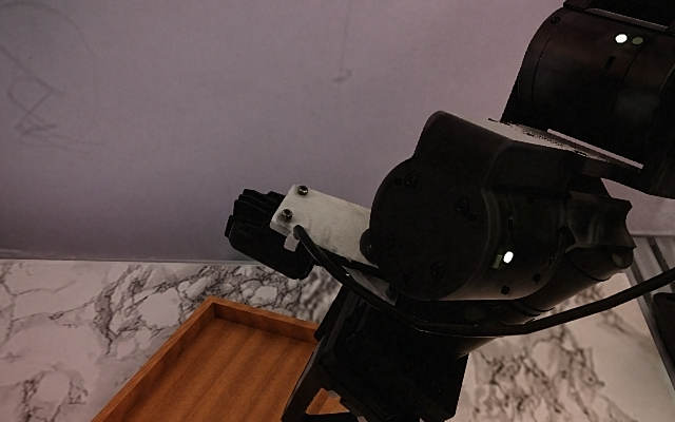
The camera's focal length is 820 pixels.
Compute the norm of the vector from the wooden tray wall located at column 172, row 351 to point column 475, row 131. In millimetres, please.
446
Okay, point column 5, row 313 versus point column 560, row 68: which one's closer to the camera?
point column 560, row 68
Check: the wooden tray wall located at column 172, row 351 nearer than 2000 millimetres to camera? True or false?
true
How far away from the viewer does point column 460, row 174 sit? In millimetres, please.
300
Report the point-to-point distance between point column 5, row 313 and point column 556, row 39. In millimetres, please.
594
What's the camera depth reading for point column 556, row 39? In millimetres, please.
357
